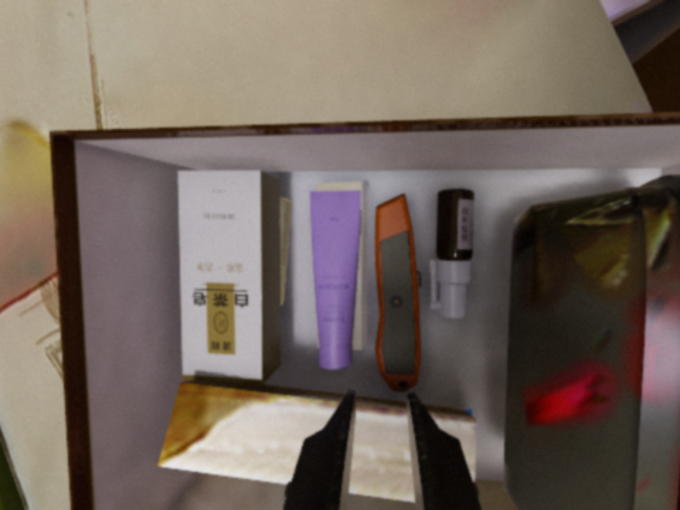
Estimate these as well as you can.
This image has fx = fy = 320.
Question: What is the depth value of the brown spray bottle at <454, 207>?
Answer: ~20.7 cm.

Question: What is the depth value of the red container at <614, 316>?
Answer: ~12.8 cm.

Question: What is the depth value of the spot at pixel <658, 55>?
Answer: ~63.0 cm.

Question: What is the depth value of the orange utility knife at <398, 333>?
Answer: ~22.9 cm.

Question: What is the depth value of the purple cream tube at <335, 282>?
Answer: ~21.5 cm.

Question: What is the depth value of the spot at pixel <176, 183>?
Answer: ~23.9 cm.

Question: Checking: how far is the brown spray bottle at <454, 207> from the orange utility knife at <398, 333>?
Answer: ~9.8 cm.

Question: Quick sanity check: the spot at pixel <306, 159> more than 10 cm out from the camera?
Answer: Yes.

